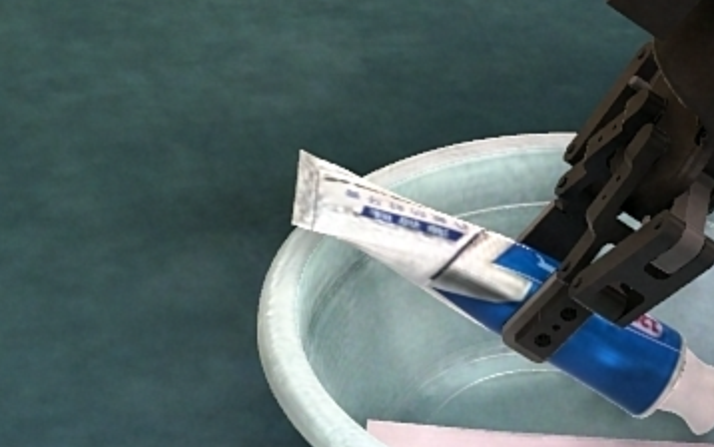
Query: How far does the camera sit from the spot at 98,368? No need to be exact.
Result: 99 centimetres
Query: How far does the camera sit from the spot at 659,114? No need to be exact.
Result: 88 centimetres
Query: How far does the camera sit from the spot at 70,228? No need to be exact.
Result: 108 centimetres
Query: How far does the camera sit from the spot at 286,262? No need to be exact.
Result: 90 centimetres
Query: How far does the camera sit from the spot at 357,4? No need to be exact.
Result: 127 centimetres
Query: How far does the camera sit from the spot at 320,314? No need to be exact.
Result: 92 centimetres
